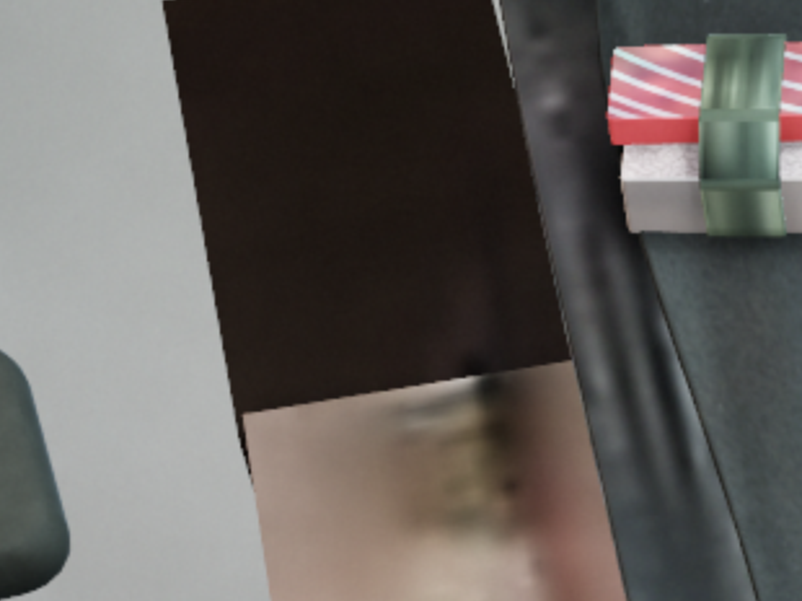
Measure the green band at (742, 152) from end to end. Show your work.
Actual span ≈ 5.2 cm
Opposite edges: (741, 235), (744, 33)
Apparent span = √((744 - 741)² + (235 - 33)²) = 202 px
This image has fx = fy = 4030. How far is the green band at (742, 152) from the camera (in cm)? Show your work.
Depth = focal length × actual span / apparent span = 4030 × 5.2 / 202 = 103.7 cm
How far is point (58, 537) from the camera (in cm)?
108.2
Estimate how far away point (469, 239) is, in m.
1.490
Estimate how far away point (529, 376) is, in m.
1.421
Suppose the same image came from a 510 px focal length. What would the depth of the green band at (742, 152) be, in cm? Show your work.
Depth = focal length × actual span / apparent span = 510 × 5.2 / 202 = 13.1 cm
